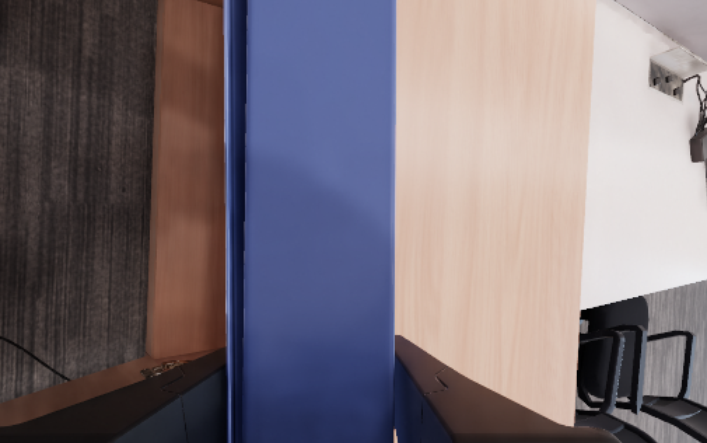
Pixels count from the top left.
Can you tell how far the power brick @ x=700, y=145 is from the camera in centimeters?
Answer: Around 135.1cm.
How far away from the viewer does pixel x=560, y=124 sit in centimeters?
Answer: Around 65.1cm.
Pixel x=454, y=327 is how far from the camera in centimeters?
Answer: Around 53.8cm.
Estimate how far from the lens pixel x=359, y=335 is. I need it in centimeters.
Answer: Around 10.9cm.
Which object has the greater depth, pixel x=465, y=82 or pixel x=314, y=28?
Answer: Pixel x=465, y=82.
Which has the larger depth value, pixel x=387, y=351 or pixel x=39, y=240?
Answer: Pixel x=39, y=240.
